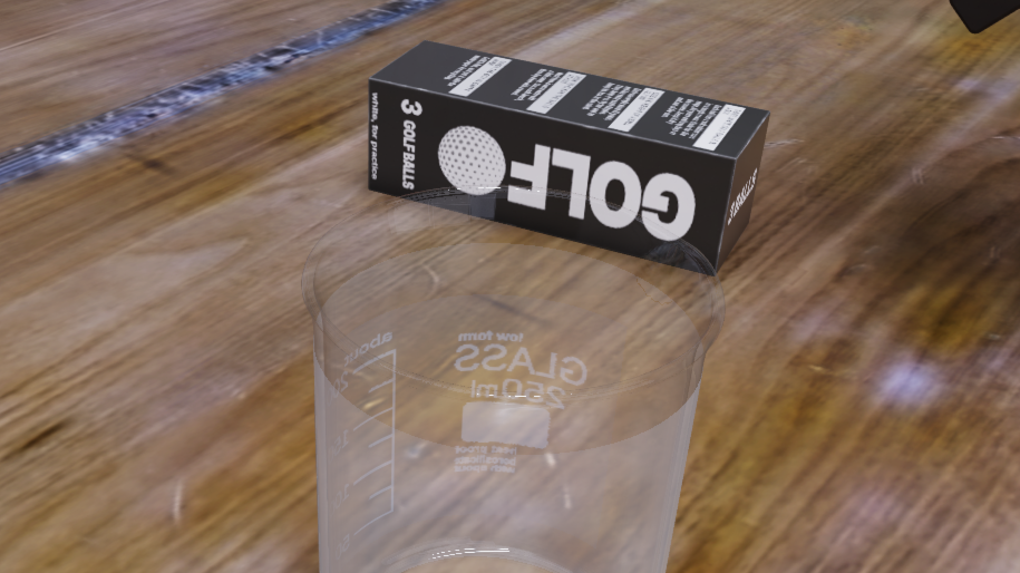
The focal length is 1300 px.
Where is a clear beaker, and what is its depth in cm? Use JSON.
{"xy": [564, 428], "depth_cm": 20.4}
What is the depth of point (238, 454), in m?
0.338
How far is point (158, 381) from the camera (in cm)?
36.3
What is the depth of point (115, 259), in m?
0.417
